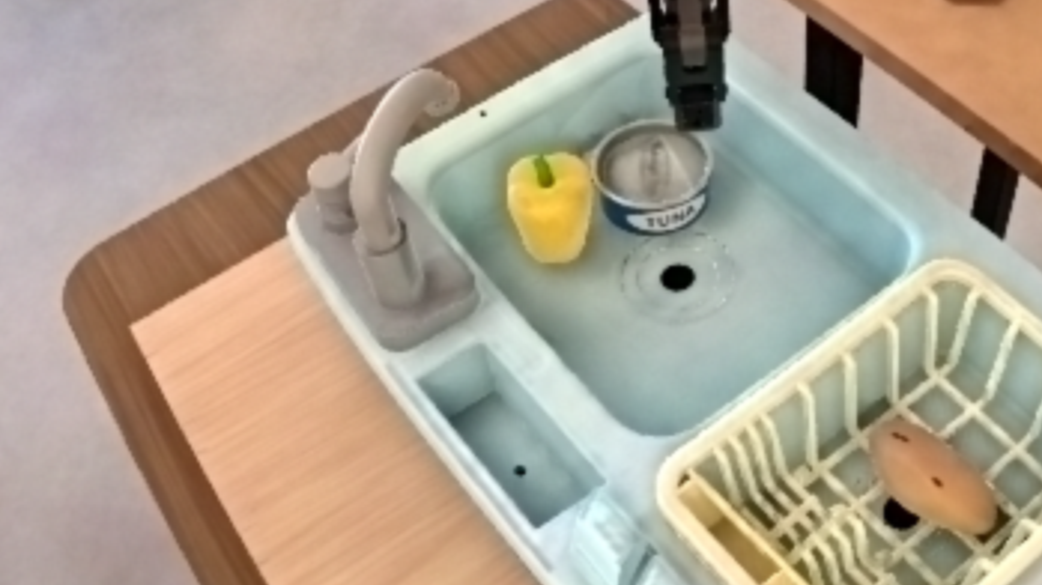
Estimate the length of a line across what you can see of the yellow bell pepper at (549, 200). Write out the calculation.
True size ≈ 5.6 cm
Endpoints: (549, 155), (549, 261)
Size in pixels = 261 - 155 = 106 px
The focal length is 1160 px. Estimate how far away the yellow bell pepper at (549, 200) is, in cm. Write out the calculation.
Distance from the camera = focal length · true size / size in pixels = 1160 · 5.6 / 106 = 61.3 cm
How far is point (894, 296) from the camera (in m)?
0.49
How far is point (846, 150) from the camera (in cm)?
56.9
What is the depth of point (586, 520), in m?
0.43
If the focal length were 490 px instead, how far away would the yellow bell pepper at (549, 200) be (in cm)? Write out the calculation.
Distance from the camera = focal length · true size / size in pixels = 490 · 5.6 / 106 = 25.9 cm
